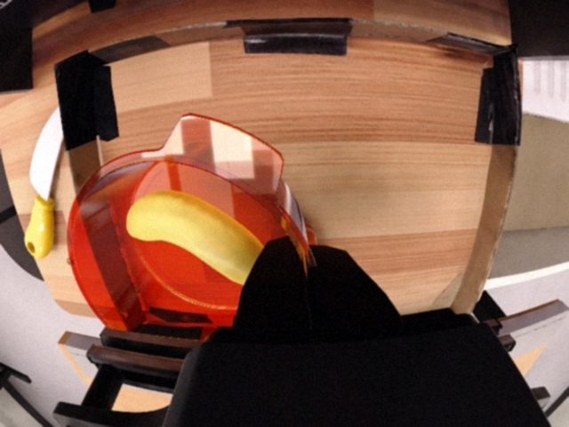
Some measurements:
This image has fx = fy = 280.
Input: dist the toy knife at column 36, row 243 to the yellow toy banana at column 236, row 243 in mm?
Output: That's roughly 182 mm.
Input: How far does the yellow toy banana at column 236, row 243 lie from the point of view of this shot in mm?
Output: About 94 mm from the camera.
Input: Could you tell me how far apart the surface at column 62, row 161 and the surface at column 460, row 122 really are in mm?
Output: My estimate is 257 mm.
